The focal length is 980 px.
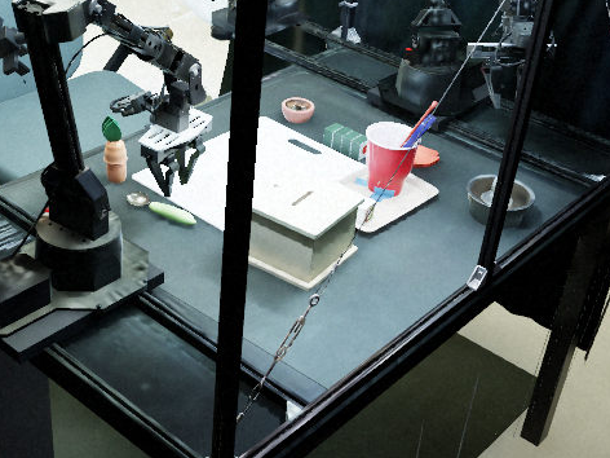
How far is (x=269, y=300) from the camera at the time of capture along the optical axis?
1.520 metres

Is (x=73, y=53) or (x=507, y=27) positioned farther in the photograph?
(x=73, y=53)

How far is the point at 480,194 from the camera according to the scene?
1.812 m

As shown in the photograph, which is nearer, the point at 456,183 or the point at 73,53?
the point at 456,183

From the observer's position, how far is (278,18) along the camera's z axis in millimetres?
2410

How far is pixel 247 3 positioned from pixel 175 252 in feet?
2.623

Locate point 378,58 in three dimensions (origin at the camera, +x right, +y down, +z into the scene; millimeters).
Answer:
(171, -398, 2317)

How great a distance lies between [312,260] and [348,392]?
24.8 centimetres

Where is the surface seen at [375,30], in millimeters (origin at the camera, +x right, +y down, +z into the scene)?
(165, -465, 2320)

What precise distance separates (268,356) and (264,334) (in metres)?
0.048

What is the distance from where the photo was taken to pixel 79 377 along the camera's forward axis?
4.303 feet

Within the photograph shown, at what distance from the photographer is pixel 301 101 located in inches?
80.48

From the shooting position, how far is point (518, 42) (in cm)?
165.8

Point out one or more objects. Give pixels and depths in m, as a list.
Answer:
- pink tray (383, 215): 1.749 m
- orange carrot (113, 145): 1.723 m
- small reddish brown bowl (296, 110): 2.035 m

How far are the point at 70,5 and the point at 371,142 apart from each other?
696 millimetres

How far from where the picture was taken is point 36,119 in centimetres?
227.6

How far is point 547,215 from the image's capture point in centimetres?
180.7
